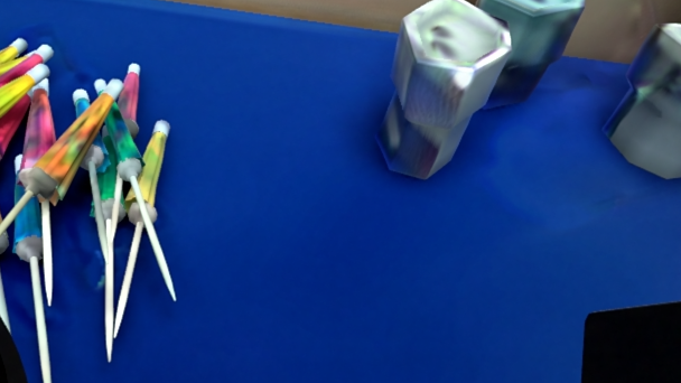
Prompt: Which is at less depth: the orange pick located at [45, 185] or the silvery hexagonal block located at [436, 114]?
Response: The orange pick, by the look of it.

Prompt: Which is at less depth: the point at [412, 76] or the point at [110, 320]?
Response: The point at [110, 320], by the look of it.

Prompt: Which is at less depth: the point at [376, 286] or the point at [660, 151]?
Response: The point at [376, 286], by the look of it.

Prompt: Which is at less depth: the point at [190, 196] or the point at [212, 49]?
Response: The point at [190, 196], by the look of it.

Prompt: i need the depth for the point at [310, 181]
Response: 253mm, roughly.

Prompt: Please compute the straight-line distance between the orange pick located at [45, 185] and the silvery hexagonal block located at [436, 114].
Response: Straight line: 132mm.

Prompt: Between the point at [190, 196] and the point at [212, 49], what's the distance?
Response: I'd say 95mm.

